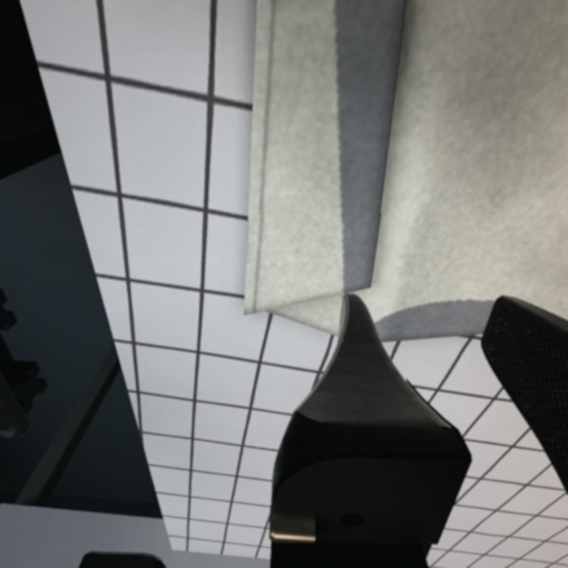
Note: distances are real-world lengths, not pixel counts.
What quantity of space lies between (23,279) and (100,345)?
12.91 inches

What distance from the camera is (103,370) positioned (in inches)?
24.75

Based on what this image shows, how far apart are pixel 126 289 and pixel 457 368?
0.672ft

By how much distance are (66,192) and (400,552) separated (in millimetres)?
1132

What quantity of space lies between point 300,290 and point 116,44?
0.416 feet

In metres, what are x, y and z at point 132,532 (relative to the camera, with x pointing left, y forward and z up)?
(0.179, 0.418, -0.295)

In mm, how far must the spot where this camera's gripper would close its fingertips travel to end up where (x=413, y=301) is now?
74

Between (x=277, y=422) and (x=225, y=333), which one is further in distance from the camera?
(x=277, y=422)

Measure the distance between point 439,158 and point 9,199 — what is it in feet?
3.889

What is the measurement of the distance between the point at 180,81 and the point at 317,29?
56 mm

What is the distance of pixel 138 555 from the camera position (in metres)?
0.047

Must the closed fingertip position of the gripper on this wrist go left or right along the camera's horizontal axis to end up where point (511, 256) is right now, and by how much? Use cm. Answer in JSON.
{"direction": "right", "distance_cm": 6.3}

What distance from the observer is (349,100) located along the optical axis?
13.1 cm

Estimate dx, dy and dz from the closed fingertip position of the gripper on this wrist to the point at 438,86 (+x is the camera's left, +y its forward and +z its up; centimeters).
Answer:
(-1.1, 1.4, 8.5)

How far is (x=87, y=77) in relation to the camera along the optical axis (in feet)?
0.453

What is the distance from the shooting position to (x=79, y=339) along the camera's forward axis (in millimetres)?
1275

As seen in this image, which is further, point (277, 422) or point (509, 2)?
point (277, 422)

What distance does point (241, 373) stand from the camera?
0.760ft

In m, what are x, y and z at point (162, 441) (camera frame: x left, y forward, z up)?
(0.097, 0.282, -0.126)

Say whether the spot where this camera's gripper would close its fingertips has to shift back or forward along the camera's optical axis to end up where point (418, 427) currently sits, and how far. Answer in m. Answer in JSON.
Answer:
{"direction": "back", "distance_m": 0.071}

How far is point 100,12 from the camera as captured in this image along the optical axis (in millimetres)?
126

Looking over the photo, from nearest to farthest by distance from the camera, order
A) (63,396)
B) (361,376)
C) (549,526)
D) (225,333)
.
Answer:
(361,376) < (225,333) < (549,526) < (63,396)

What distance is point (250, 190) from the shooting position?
0.506ft

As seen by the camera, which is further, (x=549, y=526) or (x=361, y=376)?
(x=549, y=526)

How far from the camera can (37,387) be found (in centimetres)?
28.5

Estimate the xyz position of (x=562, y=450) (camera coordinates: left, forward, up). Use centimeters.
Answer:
(-6.9, 8.7, -4.1)

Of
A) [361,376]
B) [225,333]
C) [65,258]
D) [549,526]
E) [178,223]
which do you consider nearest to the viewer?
[361,376]
